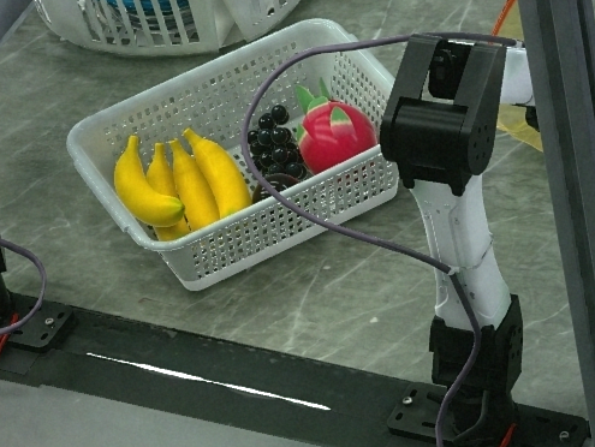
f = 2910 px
> how far the single banana at column 131, row 167 from the red dragon fruit at column 320, row 127
(1) 6 cm
(2) 11 cm
(3) 22 cm
(4) 43 cm
3
> What's the range from the camera to the single banana at column 131, row 167?
(1) 329 cm
(2) 654 cm
1
> Under 780 cm from the camera, point column 153, row 243?
(1) No
(2) Yes
2
> Estimate depth: the white plastic basket at column 91, row 150.
(1) 587 cm
(2) 331 cm
(3) 1044 cm
(4) 186 cm
2
> what depth is the red dragon fruit at column 320, row 127 at
(1) 1550 cm
(2) 710 cm
(3) 325 cm
3
> point column 424, row 376 vs point column 153, row 47, which is further away
(1) point column 153, row 47
(2) point column 424, row 376
1
